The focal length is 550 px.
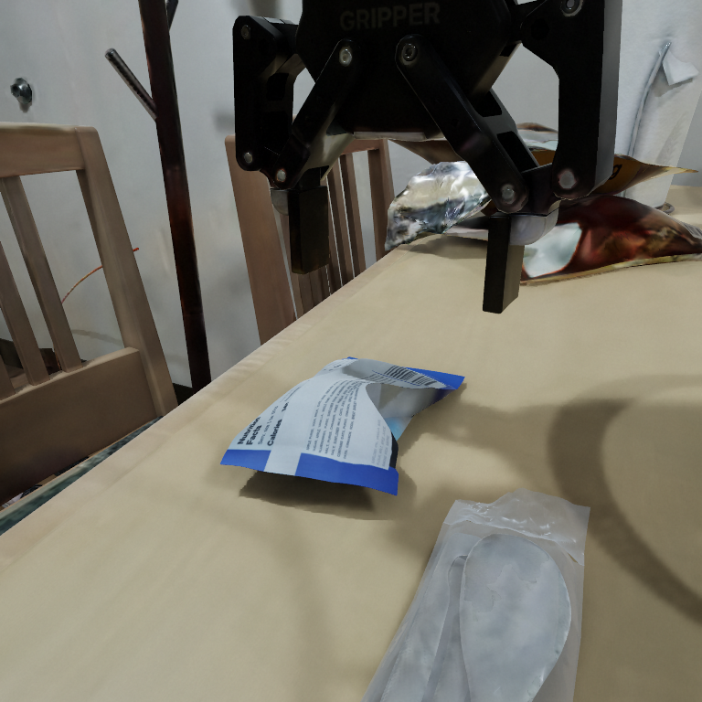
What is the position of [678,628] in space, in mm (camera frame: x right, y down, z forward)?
(103, 87, 173)

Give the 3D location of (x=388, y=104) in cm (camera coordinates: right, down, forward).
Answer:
(1.4, -8.9, 19.8)

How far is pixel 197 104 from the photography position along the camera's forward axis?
1251mm

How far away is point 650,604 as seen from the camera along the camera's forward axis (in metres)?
0.180

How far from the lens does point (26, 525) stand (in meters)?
0.211

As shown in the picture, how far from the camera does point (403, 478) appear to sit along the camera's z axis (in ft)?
0.778

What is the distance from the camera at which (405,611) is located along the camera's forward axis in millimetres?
178

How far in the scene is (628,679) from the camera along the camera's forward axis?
15.8 centimetres

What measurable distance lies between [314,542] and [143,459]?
94 millimetres

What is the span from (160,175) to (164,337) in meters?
0.465

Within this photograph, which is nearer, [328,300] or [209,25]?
[328,300]

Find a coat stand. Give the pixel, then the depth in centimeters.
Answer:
(175, 176), 100.0 centimeters

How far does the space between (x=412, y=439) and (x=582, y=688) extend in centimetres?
12.6

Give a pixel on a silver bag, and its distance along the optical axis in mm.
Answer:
[463,197], 515 mm

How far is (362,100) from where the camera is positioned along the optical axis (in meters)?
0.203

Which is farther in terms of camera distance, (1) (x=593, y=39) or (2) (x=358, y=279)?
(2) (x=358, y=279)

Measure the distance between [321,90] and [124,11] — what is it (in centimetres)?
132.0

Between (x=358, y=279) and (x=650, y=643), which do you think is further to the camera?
(x=358, y=279)

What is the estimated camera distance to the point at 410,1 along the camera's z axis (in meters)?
0.180
